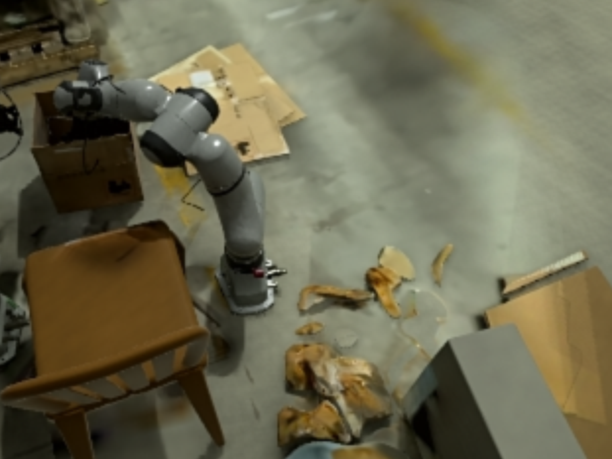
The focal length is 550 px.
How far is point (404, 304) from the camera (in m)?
1.749
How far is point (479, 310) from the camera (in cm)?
174.6
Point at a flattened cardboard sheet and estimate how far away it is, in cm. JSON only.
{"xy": [217, 60], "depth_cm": 240.8}
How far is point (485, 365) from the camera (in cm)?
118.4
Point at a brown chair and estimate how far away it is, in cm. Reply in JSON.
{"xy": [144, 339], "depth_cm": 121.5}
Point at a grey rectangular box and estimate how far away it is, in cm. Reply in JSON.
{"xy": [481, 446], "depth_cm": 114.6}
